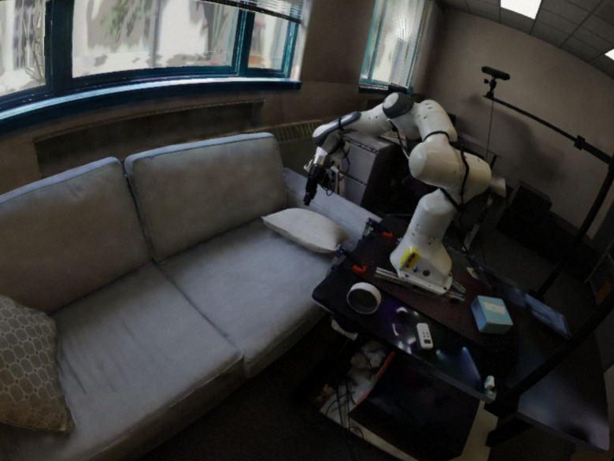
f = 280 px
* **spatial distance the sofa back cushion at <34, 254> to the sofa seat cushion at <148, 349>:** 551 millimetres.
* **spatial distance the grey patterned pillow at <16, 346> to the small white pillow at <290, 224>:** 1254 millimetres.
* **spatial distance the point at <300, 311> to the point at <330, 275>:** 370 millimetres.
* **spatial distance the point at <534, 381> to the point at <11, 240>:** 1593 millimetres.
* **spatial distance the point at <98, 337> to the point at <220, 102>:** 1423 millimetres.
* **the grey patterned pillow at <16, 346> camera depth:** 453 millimetres.
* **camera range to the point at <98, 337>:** 770 millimetres.
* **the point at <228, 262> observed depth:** 1250 millimetres.
